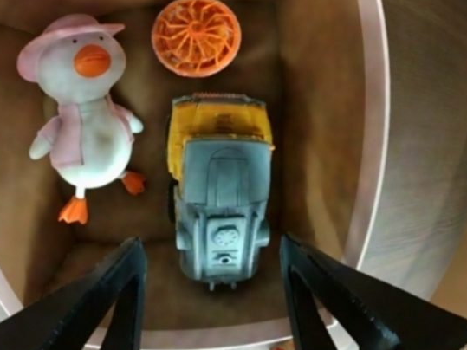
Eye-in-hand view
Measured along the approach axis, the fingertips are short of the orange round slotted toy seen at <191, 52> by 7.0 centimetres.
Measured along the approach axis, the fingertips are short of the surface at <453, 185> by 9.2 centimetres.
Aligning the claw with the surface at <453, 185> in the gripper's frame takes 33.3 centimetres to the right and 3.1 centimetres down.
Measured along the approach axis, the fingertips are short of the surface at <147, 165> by 8.1 centimetres.
